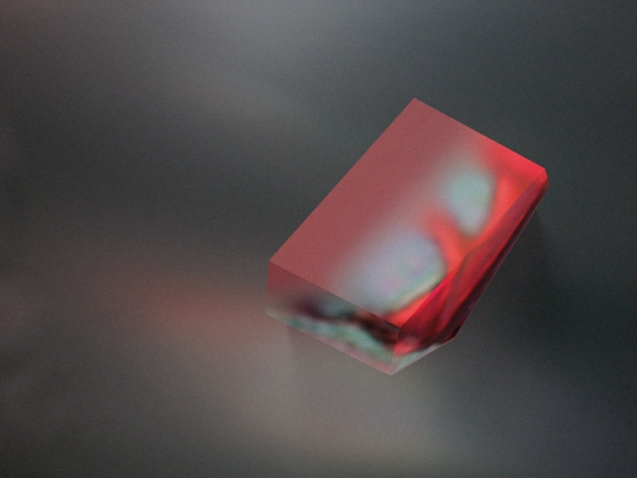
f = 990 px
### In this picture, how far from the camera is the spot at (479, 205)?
659 millimetres

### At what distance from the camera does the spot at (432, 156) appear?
651 millimetres

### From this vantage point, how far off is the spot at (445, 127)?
649 millimetres

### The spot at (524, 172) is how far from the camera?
658 millimetres

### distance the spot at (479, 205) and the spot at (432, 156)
45 millimetres

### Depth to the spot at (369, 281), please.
661 millimetres

